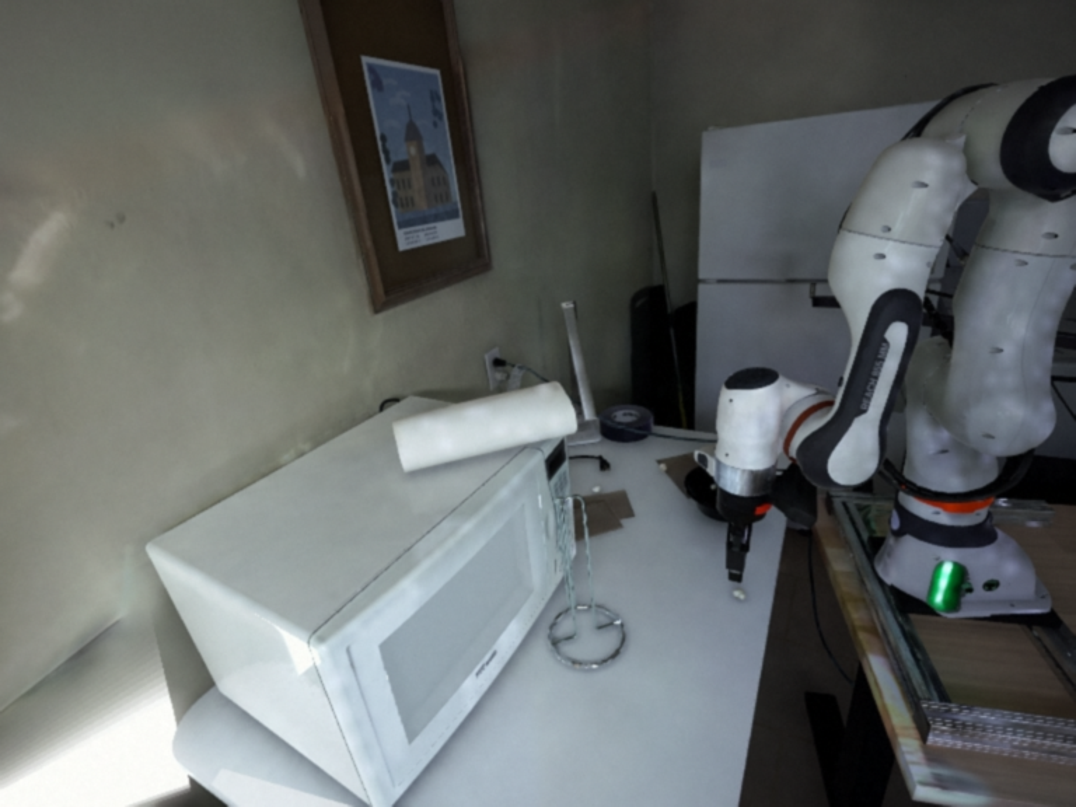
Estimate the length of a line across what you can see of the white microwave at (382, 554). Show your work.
Actual size ≈ 48.2 cm
Edge pixels: (274, 472), (512, 653)
Apparent size = sqrt((512 - 274)^2 + (653 - 472)^2) = 299 px
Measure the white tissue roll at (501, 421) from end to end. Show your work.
Actual size ≈ 28.1 cm
Edge pixels: (397, 445), (572, 405)
Apparent size = sqrt((572 - 397)^2 + (445 - 405)^2) = 180 px
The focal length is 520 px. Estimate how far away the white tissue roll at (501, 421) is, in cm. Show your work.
Depth = focal length * actual size / apparent size = 520 * 28.1 / 180 = 81.2 cm
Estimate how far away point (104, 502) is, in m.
0.71
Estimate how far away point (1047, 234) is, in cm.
60.5
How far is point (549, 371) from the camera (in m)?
1.85
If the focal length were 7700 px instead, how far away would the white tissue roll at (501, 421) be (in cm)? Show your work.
Depth = focal length * actual size / apparent size = 7700 * 28.1 / 180 = 1202.1 cm
